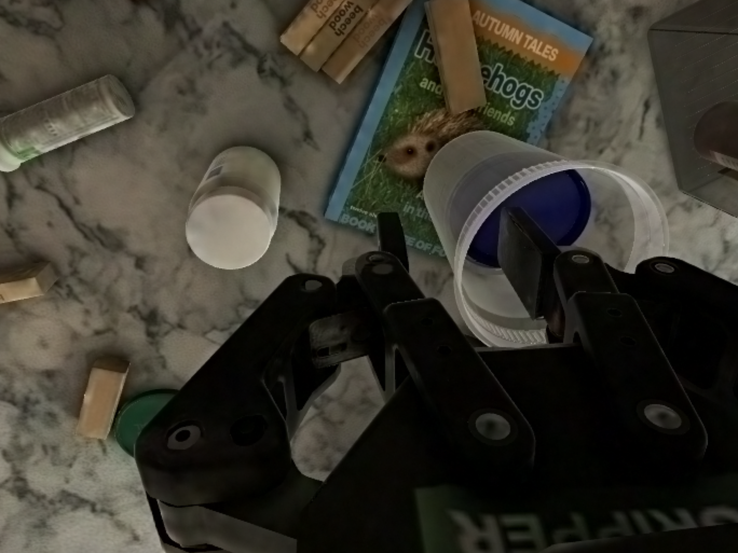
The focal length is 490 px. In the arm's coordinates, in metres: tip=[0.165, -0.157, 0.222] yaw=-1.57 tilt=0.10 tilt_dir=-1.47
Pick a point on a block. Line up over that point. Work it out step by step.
Block: at (349, 10)
Going straight down, the gripper lands at: (370, 119)
Error right in the picture ≈ -0.015 m
Error up in the picture ≈ 0.073 m
Picture right, in the arm's axes = (cos(yaw), sin(yaw)) = (cos(-1.57), sin(-1.57)) = (0.001, -1.000)
Picture up, in the arm's axes = (-sin(yaw), cos(yaw)) = (1.000, 0.001)
Move = error right * picture right + error up * picture up = -0.015 * (0.001, -1.000) + 0.073 * (1.000, 0.001) = (0.073, 0.015) m
Target = tip + move = (0.165, -0.157) + (0.073, 0.015) = (0.238, -0.142) m
Length of the move = sqrt(0.073^2 + 0.015^2) = 0.075 m
Lined up to begin with (within 0.02 m)? 0.075 >= 0.02, so no
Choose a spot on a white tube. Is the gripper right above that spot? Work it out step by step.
White tube: at (50, 125)
Going straight down, the gripper lands at: (370, 119)
Error right in the picture ≈ -0.202 m
Error up in the picture ≈ 0.012 m
Picture right, in the arm's axes = (cos(yaw), sin(yaw)) = (cos(-1.57), sin(-1.57)) = (0.001, -1.000)
Picture up, in the arm's axes = (-sin(yaw), cos(yaw)) = (1.000, 0.001)
Move = error right * picture right + error up * picture up = -0.202 * (0.001, -1.000) + 0.012 * (1.000, 0.001) = (0.012, 0.202) m
Target = tip + move = (0.165, -0.157) + (0.012, 0.202) = (0.177, 0.045) m
Length of the move = sqrt(0.012^2 + 0.202^2) = 0.202 m
Lined up (within 0.02 m)? 0.202 >= 0.02, so no
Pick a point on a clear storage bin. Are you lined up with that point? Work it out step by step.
Clear storage bin: at (705, 52)
Going straight down, the gripper lands at: (370, 119)
Error right in the picture ≈ 0.210 m
Error up in the picture ≈ 0.042 m
Picture right, in the arm's axes = (cos(yaw), sin(yaw)) = (cos(-1.57), sin(-1.57)) = (0.001, -1.000)
Picture up, in the arm's axes = (-sin(yaw), cos(yaw)) = (1.000, 0.001)
Move = error right * picture right + error up * picture up = 0.210 * (0.001, -1.000) + 0.042 * (1.000, 0.001) = (0.042, -0.210) m
Target = tip + move = (0.165, -0.157) + (0.042, -0.210) = (0.207, -0.367) m
Length of the move = sqrt(0.042^2 + (-0.210)^2) = 0.214 m
Lined up (within 0.02 m)? 0.214 >= 0.02, so no
